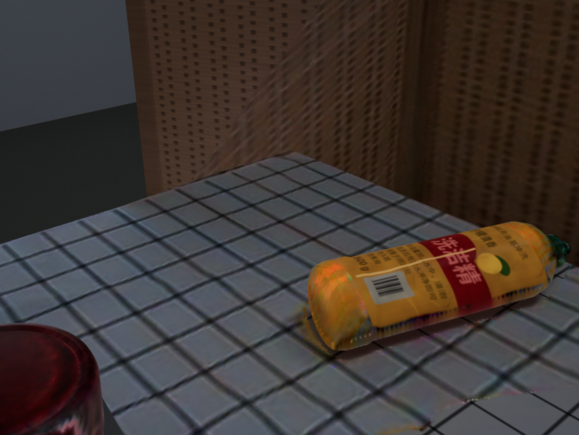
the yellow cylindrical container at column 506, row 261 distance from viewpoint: 52.3cm.
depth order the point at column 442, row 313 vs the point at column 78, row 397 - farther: The point at column 442, row 313.
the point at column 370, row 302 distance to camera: 47.8cm.
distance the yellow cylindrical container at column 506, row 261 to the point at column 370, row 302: 12.1cm.
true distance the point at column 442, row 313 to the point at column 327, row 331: 8.6cm.
